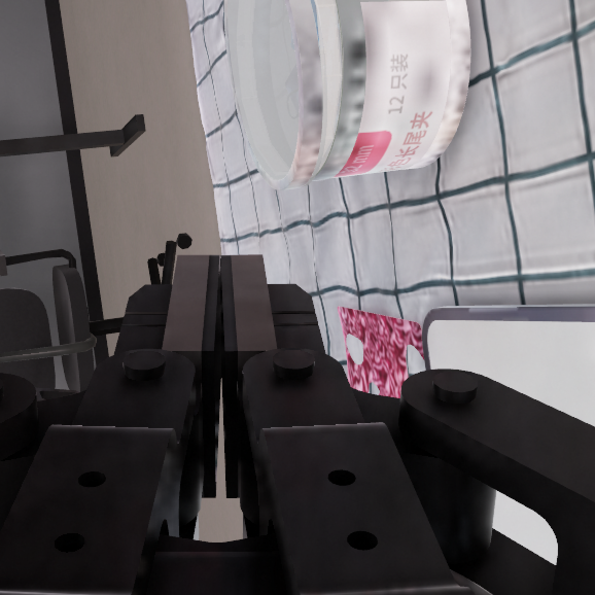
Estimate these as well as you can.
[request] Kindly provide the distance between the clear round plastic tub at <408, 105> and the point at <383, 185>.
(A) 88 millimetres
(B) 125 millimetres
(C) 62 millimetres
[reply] A
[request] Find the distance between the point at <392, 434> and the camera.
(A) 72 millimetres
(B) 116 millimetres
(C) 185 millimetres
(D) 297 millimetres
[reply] B
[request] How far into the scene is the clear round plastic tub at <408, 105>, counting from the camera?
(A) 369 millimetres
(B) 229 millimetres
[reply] A
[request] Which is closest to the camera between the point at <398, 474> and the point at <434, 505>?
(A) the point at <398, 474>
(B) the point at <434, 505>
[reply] A
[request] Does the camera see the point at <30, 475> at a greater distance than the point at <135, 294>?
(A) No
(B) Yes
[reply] A
